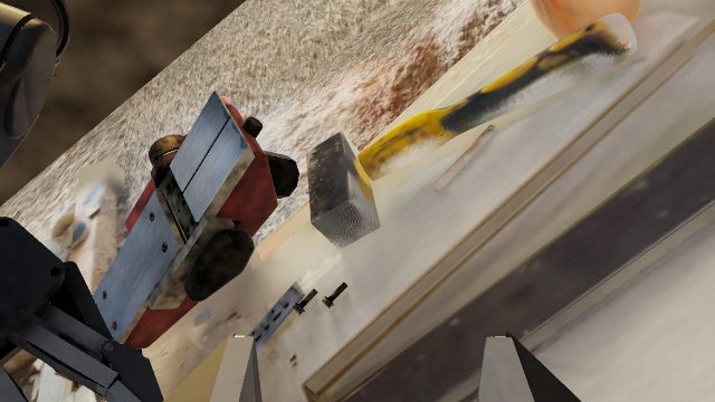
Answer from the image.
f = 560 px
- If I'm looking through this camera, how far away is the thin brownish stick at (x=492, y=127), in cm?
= 47.4
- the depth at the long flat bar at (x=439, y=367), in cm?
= 36.7
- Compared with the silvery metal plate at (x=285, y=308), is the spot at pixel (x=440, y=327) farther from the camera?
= no
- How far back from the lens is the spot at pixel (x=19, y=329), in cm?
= 26.1
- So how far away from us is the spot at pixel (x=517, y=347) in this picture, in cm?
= 13.1
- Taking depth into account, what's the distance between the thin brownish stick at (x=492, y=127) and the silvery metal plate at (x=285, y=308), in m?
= 0.235
